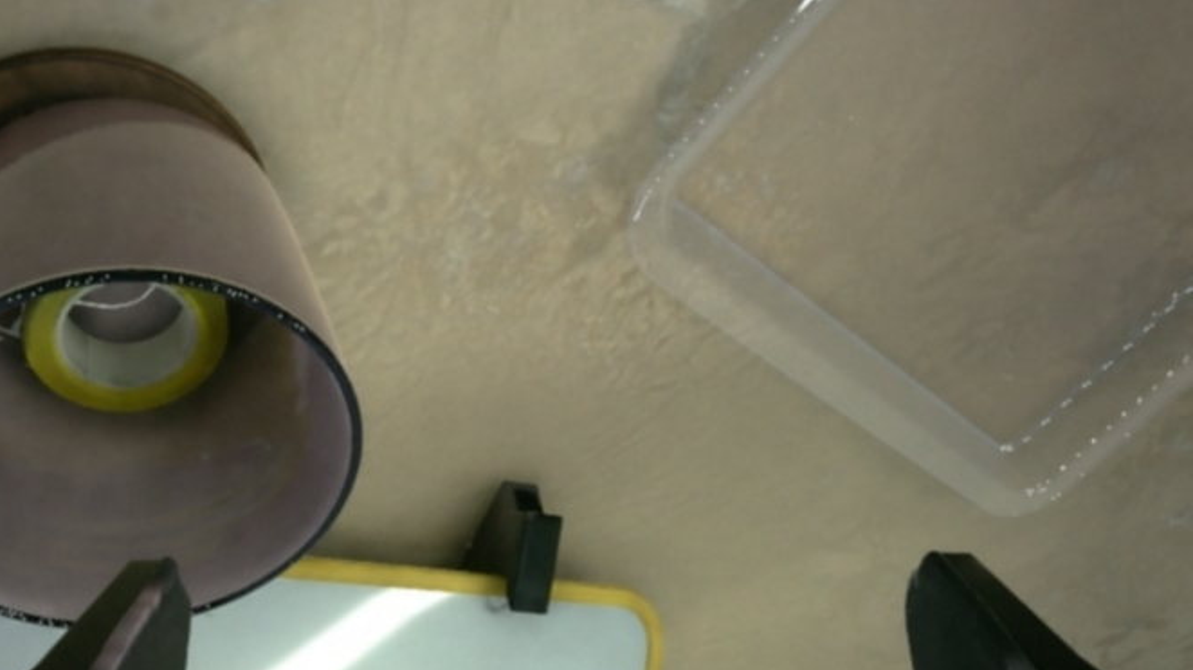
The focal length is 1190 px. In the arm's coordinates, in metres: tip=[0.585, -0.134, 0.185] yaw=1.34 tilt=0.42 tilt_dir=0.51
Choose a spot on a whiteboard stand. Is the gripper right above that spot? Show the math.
Whiteboard stand: at (523, 557)
Where the gripper would land: (308, 78)
Offset right in the picture ≈ 0.048 m
Offset up in the picture ≈ -0.151 m
Picture right, in the arm's axes = (cos(yaw), sin(yaw)) = (cos(1.34), sin(1.34)) = (0.229, 0.973)
Picture up, in the arm's axes = (-sin(yaw), cos(yaw)) = (-0.973, 0.229)
Move = offset right × picture right + offset up × picture up = 0.048 × (0.229, 0.973) + (-0.151) × (-0.973, 0.229) = (0.158, 0.012) m
Target = tip + move = (0.585, -0.134) + (0.158, 0.012) = (0.743, -0.122) m
Distance to move = √(0.158² + 0.012²) = 0.158 m
Lined up (within 0.02 m)? 0.158 ≥ 0.02, so no
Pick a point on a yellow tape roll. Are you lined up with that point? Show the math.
Yellow tape roll: at (109, 379)
Where the gripper would land: (308, 78)
Offset right in the picture ≈ -0.059 m
Offset up in the picture ≈ -0.058 m
Picture right, in the arm's axes = (cos(yaw), sin(yaw)) = (cos(1.34), sin(1.34)) = (0.229, 0.973)
Picture up, in the arm's axes = (-sin(yaw), cos(yaw)) = (-0.973, 0.229)
Move = offset right × picture right + offset up × picture up = -0.059 × (0.229, 0.973) + (-0.058) × (-0.973, 0.229) = (0.043, -0.071) m
Target = tip + move = (0.585, -0.134) + (0.043, -0.071) = (0.628, -0.205) m
Distance to move = √(0.043² + (-0.071)²) = 0.083 m
Lined up (within 0.02 m)? 0.083 ≥ 0.02, so no
